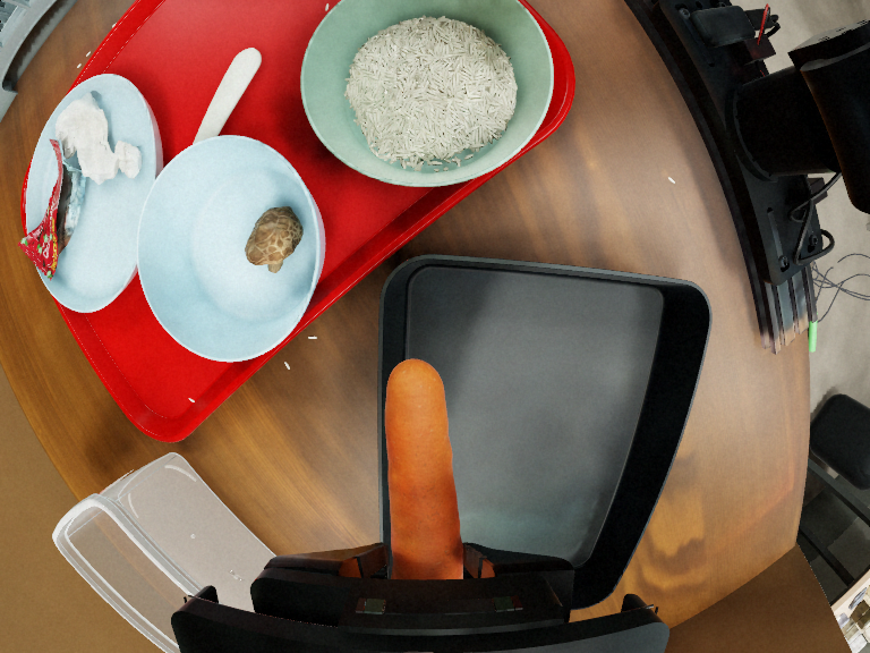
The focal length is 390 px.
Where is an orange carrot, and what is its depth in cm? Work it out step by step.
Position in the image: (415, 510)
Opposite edges: (388, 471), (452, 468)
Span in the image = √((452 - 388)² + (471 - 468)²) = 64 px
True span ≈ 2.0 cm
Depth = focal length × true span / span in the image = 390 × 2.0 / 64 = 12.2 cm
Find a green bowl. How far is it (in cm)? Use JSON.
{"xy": [320, 84], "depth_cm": 16.4}
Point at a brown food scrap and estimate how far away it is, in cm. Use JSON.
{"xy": [261, 245], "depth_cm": 18.8}
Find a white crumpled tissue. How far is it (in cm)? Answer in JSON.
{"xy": [77, 124], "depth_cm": 17.6}
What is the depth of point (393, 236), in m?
0.204
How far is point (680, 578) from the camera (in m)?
0.296
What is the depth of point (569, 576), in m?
0.077
